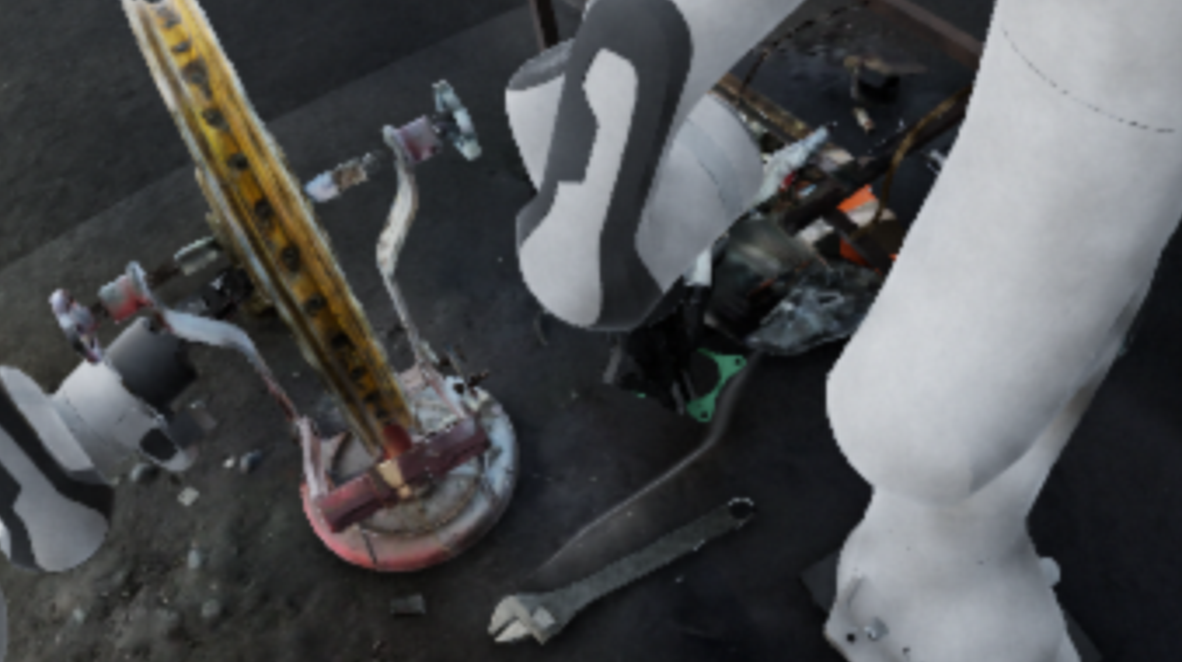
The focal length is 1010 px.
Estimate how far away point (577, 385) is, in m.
1.03
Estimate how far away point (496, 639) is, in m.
0.82
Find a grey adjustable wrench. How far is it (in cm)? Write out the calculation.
Position in the image: (591, 590)
Endpoints: (492, 637), (732, 532)
Apparent span = sqrt((732 - 492)^2 + (637 - 532)^2) = 262 px
Physical span ≈ 21.9 cm
Depth = focal length * physical span / apparent span = 1010 * 21.9 / 262 = 84.4 cm
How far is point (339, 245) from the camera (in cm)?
121.4
